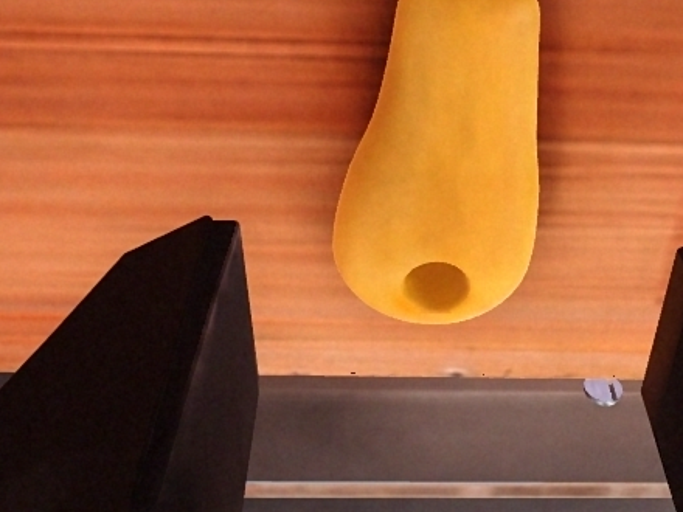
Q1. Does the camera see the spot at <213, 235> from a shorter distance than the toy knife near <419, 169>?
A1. Yes.

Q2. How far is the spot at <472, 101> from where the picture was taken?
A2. ~92mm.

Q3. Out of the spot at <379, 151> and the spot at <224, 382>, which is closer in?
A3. The spot at <224, 382>.

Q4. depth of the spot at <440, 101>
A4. ~93mm.

